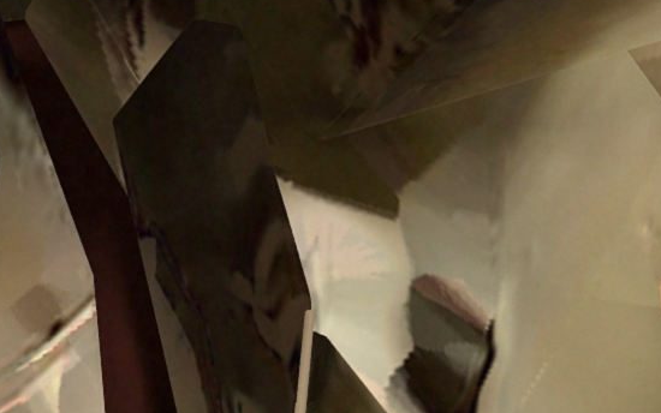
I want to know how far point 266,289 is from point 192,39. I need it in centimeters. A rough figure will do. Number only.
8
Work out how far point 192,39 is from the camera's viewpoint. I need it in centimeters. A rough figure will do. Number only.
34
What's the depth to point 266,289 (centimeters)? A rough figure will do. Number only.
30
